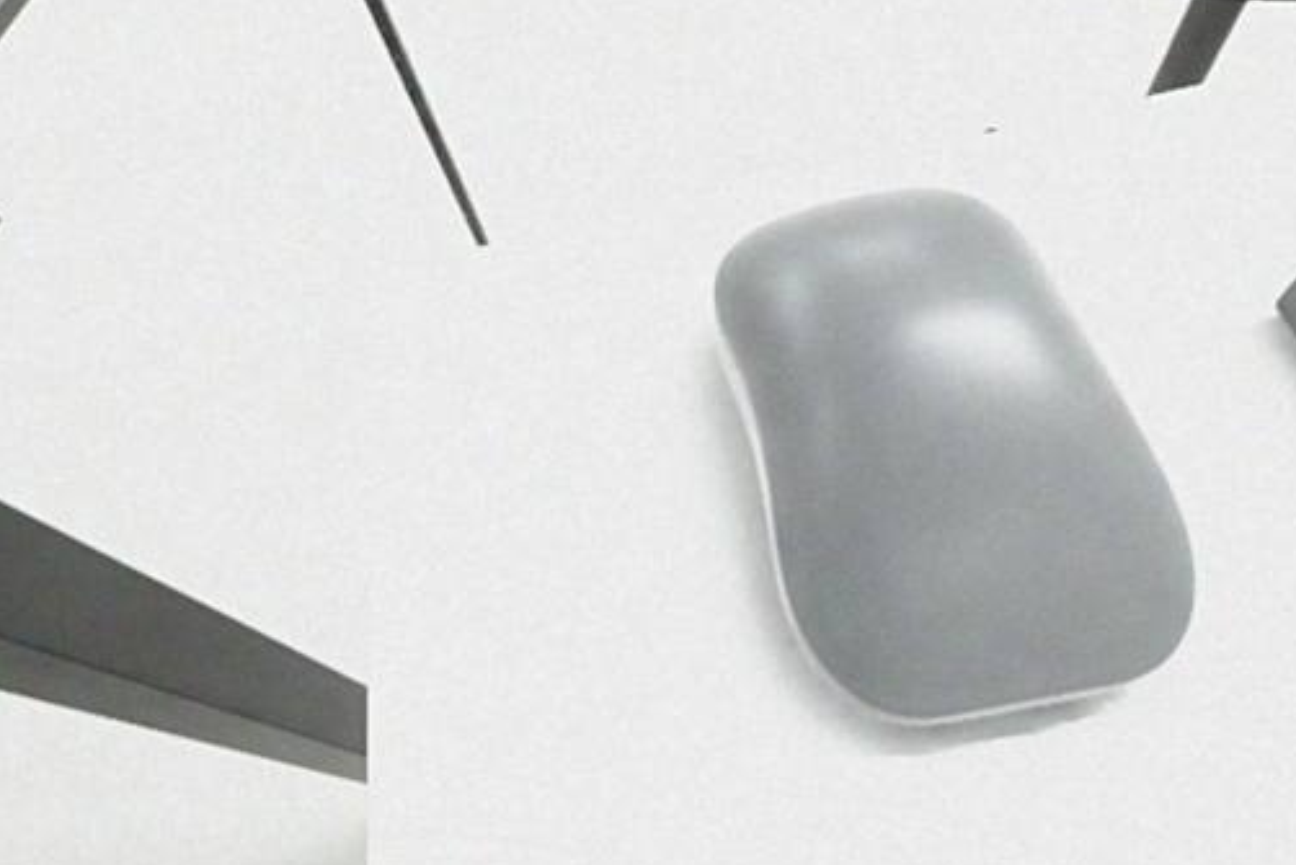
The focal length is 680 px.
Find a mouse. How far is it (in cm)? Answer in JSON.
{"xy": [938, 388], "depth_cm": 9.6}
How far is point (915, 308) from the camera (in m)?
0.101
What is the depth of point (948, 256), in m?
0.105
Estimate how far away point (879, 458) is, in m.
0.096
